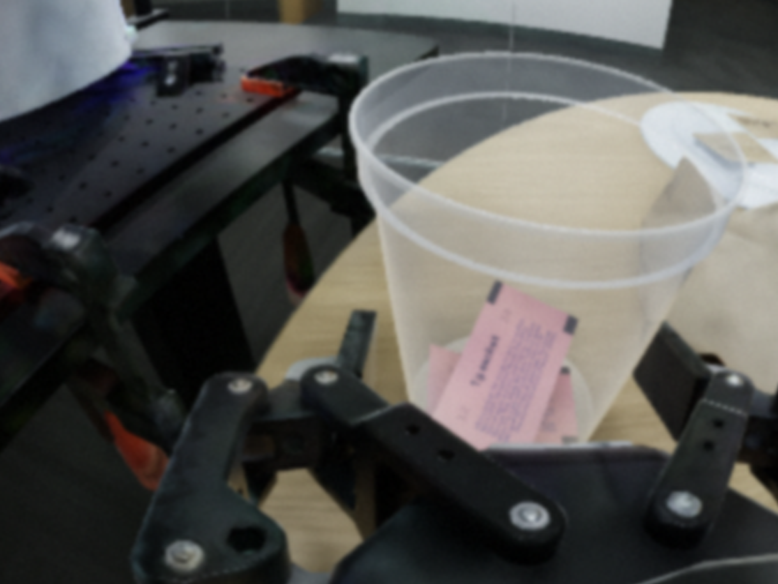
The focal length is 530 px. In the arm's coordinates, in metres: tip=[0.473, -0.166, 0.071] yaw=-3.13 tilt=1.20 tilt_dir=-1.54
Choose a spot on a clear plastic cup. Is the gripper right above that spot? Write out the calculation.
Clear plastic cup: pixel (529, 183)
Spot straight below the gripper: (503, 353)
Gap right in the image ≈ 0.006 m
Gap up in the image ≈ 0.031 m
Image right, in the arm's axes = (cos(yaw), sin(yaw)) = (cos(-3.13), sin(-3.13)) = (-1.000, -0.012)
Image up, in the arm's axes = (-sin(yaw), cos(yaw)) = (0.012, -1.000)
Move = gap right × image right + gap up × image up = 0.006 × (-1.000, -0.012) + 0.031 × (0.012, -1.000) = (-0.006, -0.031) m
Target = tip + move = (0.473, -0.166) + (-0.006, -0.031) = (0.467, -0.197) m
Length of the move = √((-0.006)² + (-0.031)²) = 0.032 m
Lined up (within 0.02 m)? 0.032 ≥ 0.02, so no
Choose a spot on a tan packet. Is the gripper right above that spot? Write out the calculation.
Tan packet: pixel (756, 128)
Spot straight below the gripper: (503, 353)
Gap right in the image ≈ 0.237 m
Gap up in the image ≈ 0.233 m
Image right, in the arm's axes = (cos(yaw), sin(yaw)) = (cos(-3.13), sin(-3.13)) = (-1.000, -0.012)
Image up, in the arm's axes = (-sin(yaw), cos(yaw)) = (0.012, -1.000)
Move = gap right × image right + gap up × image up = 0.237 × (-1.000, -0.012) + 0.233 × (0.012, -1.000) = (-0.234, -0.236) m
Target = tip + move = (0.473, -0.166) + (-0.234, -0.236) = (0.239, -0.402) m
Length of the move = √((-0.234)² + (-0.236)²) = 0.332 m
Lined up (within 0.02 m)? 0.332 ≥ 0.02, so no
